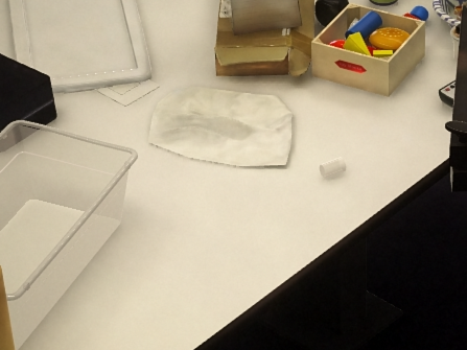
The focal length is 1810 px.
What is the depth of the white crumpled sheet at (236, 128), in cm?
274.1
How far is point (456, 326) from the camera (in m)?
3.465
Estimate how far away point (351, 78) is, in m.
2.760
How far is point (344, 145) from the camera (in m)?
2.646
